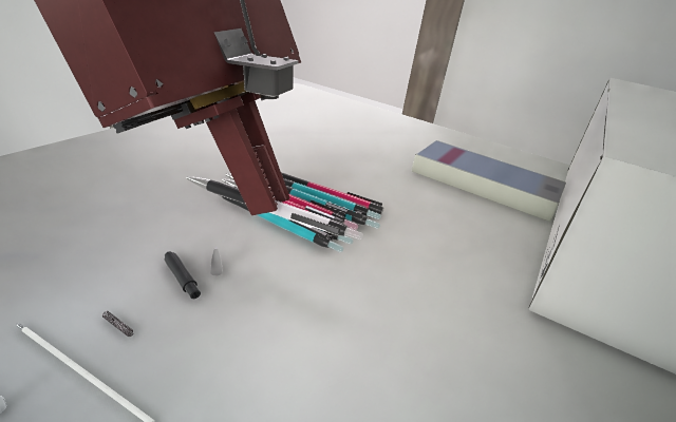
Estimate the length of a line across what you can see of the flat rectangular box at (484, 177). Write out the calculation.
Actual size ≈ 15.6 cm
Opposite edges: (415, 154), (558, 202)
Size in the image = sqrt((558 - 415)^2 + (202 - 154)^2) = 151 px
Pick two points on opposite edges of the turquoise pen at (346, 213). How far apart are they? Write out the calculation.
Actual size ≈ 9.2 cm
Opposite edges: (290, 191), (379, 226)
Size in the image = sqrt((379 - 290)^2 + (226 - 191)^2) = 96 px
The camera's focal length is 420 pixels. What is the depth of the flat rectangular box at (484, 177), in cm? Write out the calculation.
Distance = focal length * actual size / size in the image = 420 * 15.6 / 151 = 43.4 cm
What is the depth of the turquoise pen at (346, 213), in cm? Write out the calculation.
Distance = focal length * actual size / size in the image = 420 * 9.2 / 96 = 40.2 cm
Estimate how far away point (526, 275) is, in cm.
34.7
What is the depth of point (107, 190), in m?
0.376
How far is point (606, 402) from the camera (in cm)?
24.8
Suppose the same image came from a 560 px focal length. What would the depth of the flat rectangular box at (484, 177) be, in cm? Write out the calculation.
Distance = focal length * actual size / size in the image = 560 * 15.6 / 151 = 57.9 cm
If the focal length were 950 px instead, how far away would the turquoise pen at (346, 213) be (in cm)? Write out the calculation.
Distance = focal length * actual size / size in the image = 950 * 9.2 / 96 = 91.0 cm
